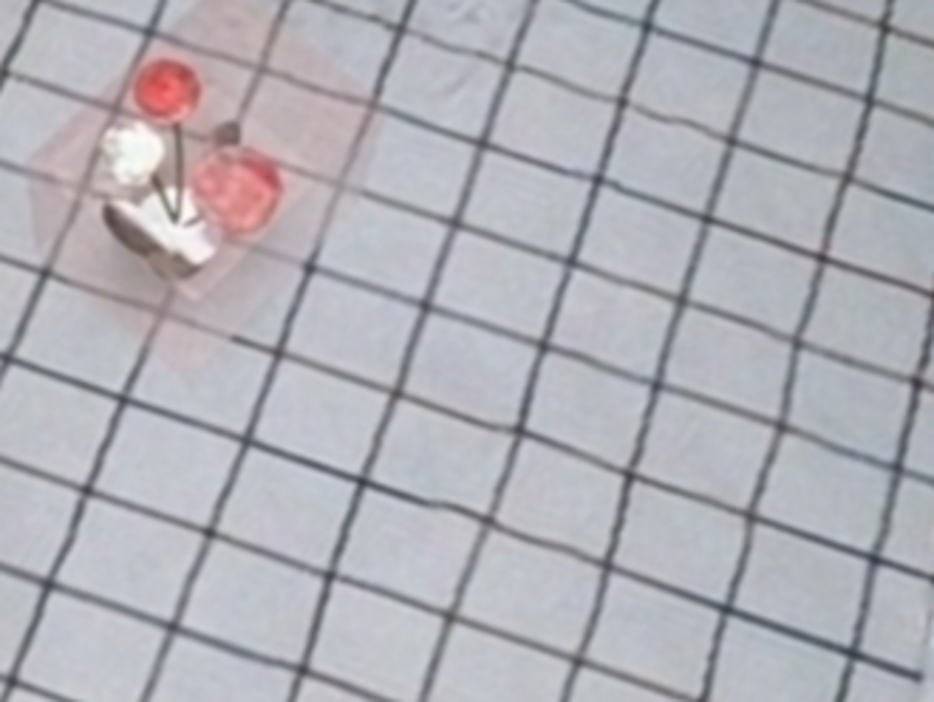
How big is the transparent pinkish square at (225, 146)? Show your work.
True size ~ 13.0 cm
Endpoints: (85, 294), (318, 50)
Apparent size = sqrt((318 - 85)**2 + (294 - 50)**2) = 337 px
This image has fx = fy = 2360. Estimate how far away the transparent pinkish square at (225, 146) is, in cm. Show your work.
Depth = focal length * true size / apparent size = 2360 * 13.0 / 337 = 91.0 cm
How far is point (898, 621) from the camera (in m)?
0.89
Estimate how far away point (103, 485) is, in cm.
89.0
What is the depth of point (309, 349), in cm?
92.2
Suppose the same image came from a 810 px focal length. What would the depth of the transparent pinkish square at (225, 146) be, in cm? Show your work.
Depth = focal length * true size / apparent size = 810 * 13.0 / 337 = 31.2 cm
